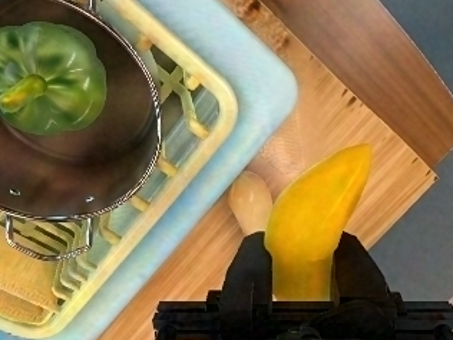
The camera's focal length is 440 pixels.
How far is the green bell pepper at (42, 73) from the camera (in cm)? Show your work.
Actual size ≈ 4.5 cm
Edges: (42, 21), (42, 134)
Size in the image = 134 − 21 = 113 px
Depth = focal length × actual size / size in the image = 440 × 4.5 / 113 = 17.5 cm
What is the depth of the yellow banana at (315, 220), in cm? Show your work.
Actual size ≈ 2.7 cm
Edges: (272, 206), (343, 229)
Size in the image = √((343 − 272)² + (229 − 206)²) = 75 px
Depth = focal length × actual size / size in the image = 440 × 2.7 / 75 = 15.8 cm
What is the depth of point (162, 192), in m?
0.222
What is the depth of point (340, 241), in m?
0.170
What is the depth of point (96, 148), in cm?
25.2
